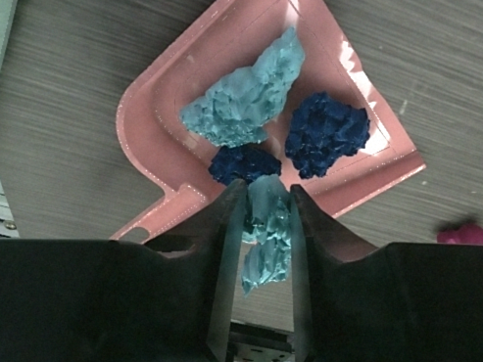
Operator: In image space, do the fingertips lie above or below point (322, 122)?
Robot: Below.
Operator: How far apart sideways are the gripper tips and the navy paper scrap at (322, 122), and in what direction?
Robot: Right by 27 mm.
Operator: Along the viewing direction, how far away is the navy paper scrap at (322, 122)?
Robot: 152 mm.
